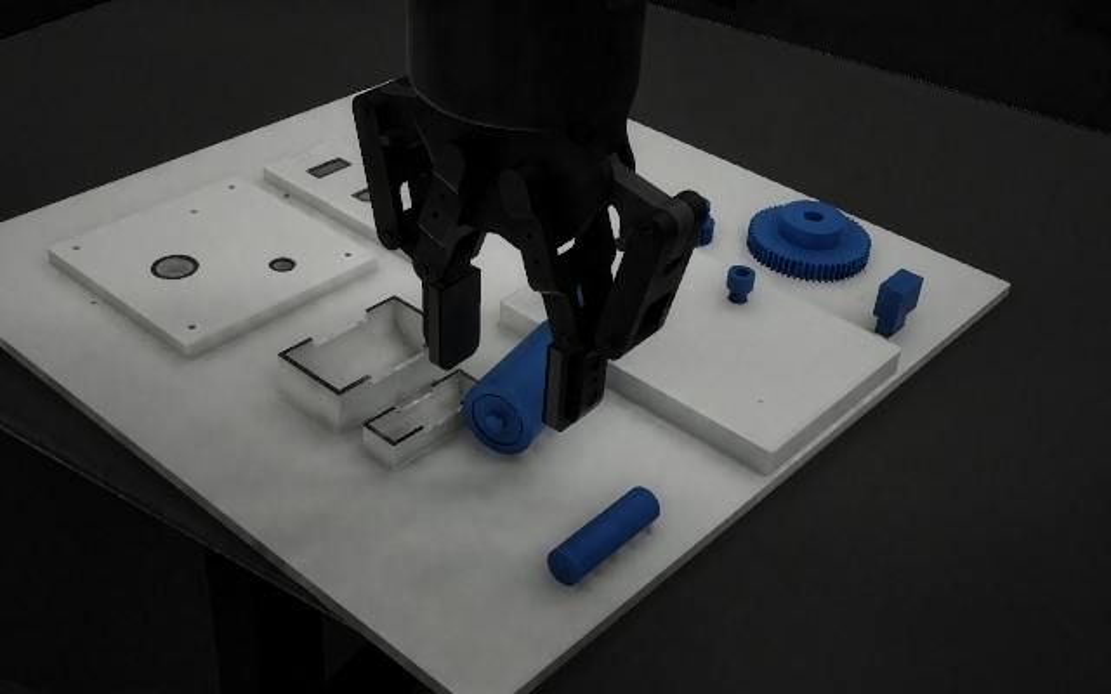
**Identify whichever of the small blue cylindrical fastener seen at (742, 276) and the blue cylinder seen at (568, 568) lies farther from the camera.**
small blue cylindrical fastener

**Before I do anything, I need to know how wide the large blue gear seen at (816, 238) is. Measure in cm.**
6.2

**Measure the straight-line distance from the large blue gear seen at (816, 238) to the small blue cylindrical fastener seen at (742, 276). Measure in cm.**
7.6

